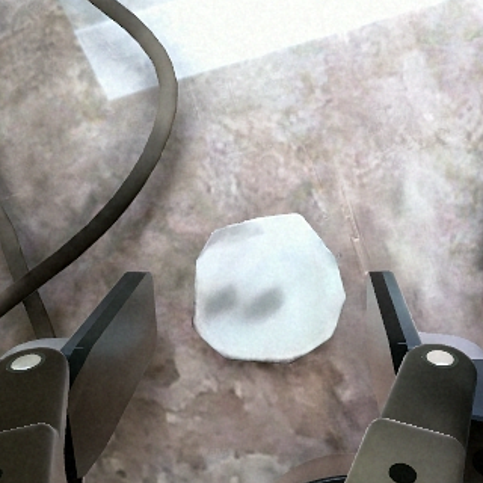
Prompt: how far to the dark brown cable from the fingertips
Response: 0.052 m

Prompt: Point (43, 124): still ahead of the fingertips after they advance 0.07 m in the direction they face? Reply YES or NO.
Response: NO

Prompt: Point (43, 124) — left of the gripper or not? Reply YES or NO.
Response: YES

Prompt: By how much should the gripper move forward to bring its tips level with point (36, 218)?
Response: 0.022 m

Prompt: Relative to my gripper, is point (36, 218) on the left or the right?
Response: Left

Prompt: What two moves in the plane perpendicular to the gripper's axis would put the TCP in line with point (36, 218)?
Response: Left by 0.068 m, up by 0.016 m

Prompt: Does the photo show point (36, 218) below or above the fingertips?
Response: Above

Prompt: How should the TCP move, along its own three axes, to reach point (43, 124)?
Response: Left by 0.068 m, up by 0.042 m, forward by 0.031 m

